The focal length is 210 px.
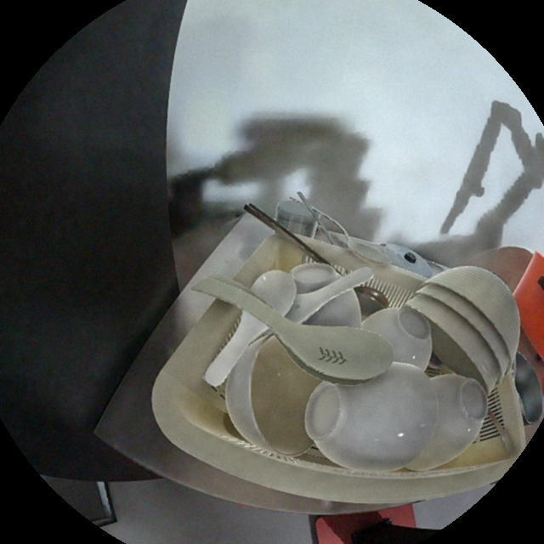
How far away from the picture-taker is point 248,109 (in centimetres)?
41.4

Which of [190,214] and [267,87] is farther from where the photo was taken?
[190,214]

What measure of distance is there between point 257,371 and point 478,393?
251mm

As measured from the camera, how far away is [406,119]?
0.34m

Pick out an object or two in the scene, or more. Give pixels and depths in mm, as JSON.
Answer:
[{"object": "white bowl", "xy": [382, 437], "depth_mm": 96}, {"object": "long steel spoon", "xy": [365, 252], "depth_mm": 280}, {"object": "white spoon", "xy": [320, 295], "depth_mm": 193}]

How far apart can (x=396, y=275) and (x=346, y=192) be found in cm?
31.3

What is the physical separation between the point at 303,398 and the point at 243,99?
60.4 cm

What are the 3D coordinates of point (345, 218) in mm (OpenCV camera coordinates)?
(198, -145, 536)

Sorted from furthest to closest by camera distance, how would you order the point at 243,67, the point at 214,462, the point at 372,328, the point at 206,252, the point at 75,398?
1. the point at 206,252
2. the point at 243,67
3. the point at 372,328
4. the point at 75,398
5. the point at 214,462

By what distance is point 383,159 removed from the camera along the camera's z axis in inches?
16.51

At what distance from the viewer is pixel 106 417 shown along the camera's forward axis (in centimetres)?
14.5

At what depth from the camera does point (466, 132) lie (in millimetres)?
295

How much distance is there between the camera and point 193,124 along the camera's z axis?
17.90 inches

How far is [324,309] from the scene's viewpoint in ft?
0.65

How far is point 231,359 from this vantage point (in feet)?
0.51

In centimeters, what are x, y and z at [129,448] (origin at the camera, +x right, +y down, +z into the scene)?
(-14.6, 18.1, 12.9)

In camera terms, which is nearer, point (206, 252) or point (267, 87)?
point (267, 87)

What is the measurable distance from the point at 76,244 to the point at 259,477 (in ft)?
0.68
